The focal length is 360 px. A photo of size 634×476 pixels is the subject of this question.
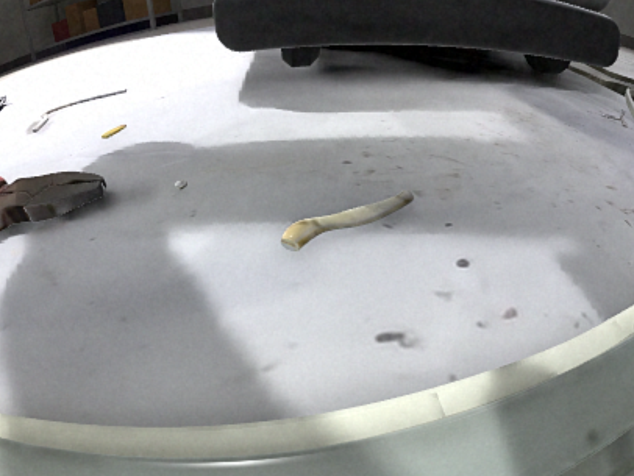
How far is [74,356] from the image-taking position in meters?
0.095

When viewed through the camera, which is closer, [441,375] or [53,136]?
[441,375]

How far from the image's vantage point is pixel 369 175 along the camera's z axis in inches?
7.09

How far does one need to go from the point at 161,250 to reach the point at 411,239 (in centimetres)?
10.1

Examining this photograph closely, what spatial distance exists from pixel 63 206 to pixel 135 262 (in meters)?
0.068

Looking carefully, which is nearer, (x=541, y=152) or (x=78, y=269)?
(x=78, y=269)

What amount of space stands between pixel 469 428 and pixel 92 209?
0.190 metres

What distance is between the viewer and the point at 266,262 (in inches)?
5.16

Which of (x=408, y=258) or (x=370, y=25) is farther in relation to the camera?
(x=370, y=25)

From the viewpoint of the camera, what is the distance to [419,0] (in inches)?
10.47

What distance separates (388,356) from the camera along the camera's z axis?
98 mm

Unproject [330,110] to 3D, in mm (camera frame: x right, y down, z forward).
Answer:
(11, -98, 264)

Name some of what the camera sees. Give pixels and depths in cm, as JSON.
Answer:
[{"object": "red handled pliers", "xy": [60, 197], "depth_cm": 15.2}, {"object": "bent cream stick", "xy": [317, 227], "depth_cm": 13.8}]

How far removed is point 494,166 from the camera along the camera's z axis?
0.611 feet

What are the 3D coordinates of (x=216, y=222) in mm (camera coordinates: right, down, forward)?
(-44, -7, 152)

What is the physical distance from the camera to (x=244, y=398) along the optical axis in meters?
0.088

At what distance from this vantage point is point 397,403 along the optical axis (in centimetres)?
7.2

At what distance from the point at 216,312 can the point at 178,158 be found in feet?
0.433
